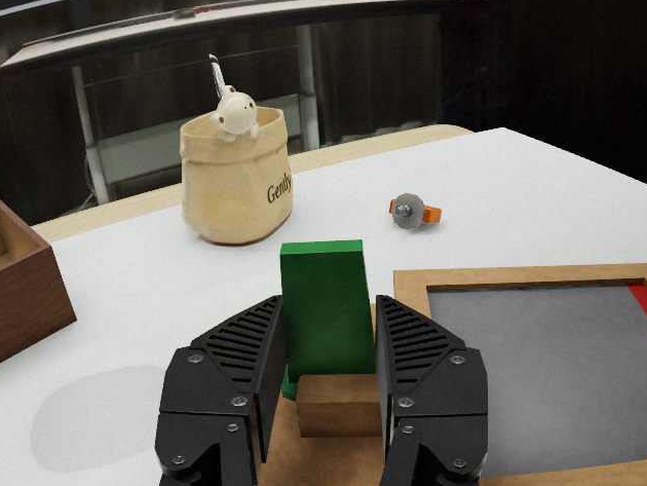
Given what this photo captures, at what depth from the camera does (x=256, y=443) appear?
0.456ft

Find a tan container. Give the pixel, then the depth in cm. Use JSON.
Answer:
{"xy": [255, 200], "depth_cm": 34.8}

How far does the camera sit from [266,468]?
0.193 meters

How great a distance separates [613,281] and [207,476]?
0.222 meters

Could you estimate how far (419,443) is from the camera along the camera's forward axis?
11.7 cm

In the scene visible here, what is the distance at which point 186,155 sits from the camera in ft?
1.140

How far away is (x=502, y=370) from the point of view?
20.7 centimetres

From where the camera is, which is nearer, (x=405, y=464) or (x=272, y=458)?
(x=405, y=464)

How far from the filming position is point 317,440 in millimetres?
204

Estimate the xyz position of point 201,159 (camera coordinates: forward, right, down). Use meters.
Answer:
(0.340, -0.078, -0.053)

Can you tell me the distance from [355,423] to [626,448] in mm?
102

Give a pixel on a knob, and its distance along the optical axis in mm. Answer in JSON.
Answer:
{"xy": [411, 207], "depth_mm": 359}

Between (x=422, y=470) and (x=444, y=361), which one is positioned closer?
(x=422, y=470)

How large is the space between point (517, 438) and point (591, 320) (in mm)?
84

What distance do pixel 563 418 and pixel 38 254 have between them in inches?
10.37

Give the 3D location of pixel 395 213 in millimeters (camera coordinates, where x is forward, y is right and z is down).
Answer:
(351, 47, -19)

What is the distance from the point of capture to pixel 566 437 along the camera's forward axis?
17.2cm

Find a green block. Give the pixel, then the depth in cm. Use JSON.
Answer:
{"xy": [336, 284], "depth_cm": 18.8}

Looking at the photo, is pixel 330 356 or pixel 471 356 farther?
pixel 330 356

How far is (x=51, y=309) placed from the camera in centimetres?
28.1
